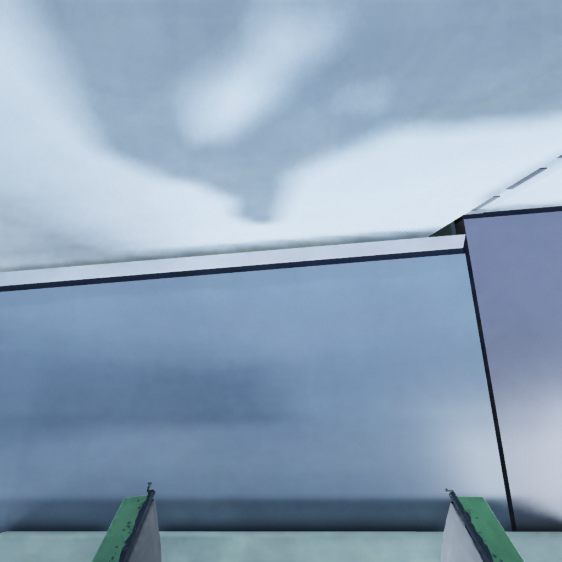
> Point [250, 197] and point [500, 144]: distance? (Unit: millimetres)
around 68 mm
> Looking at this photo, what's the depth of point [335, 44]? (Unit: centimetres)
around 4.7 cm
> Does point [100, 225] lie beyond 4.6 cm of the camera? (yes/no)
yes
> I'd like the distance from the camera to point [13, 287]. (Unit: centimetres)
around 15.8 cm
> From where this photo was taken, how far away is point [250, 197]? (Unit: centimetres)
around 10.0 cm
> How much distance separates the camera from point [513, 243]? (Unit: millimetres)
around 160 mm
